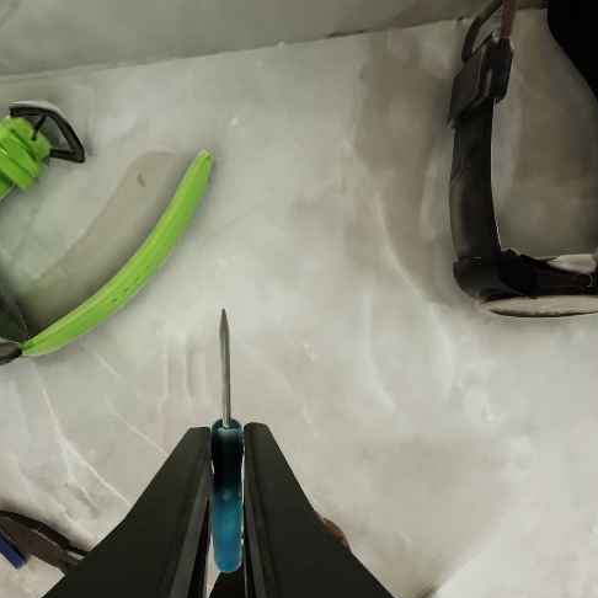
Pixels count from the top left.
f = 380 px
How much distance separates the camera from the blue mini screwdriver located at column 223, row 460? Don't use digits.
Seven centimetres

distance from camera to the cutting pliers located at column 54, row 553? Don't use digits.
Fifteen centimetres

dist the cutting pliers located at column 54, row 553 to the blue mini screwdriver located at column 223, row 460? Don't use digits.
Sixteen centimetres

